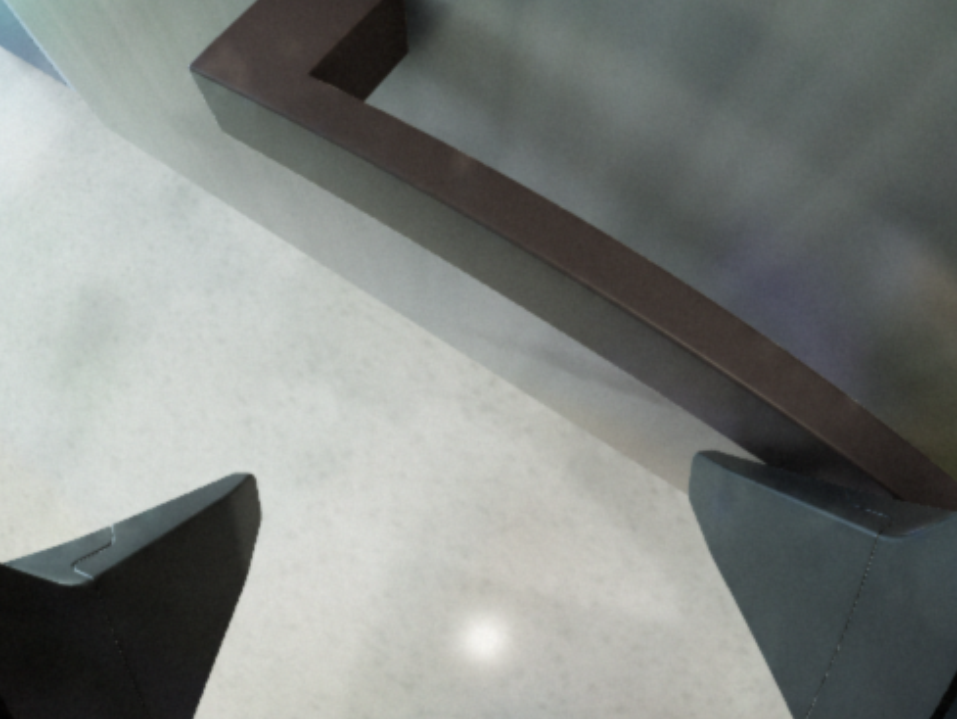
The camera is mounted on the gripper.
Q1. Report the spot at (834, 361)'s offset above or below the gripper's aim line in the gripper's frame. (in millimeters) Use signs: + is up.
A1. 23

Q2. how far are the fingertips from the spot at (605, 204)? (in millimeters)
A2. 67

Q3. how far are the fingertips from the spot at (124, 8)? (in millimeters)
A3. 200

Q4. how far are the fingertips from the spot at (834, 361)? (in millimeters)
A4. 87

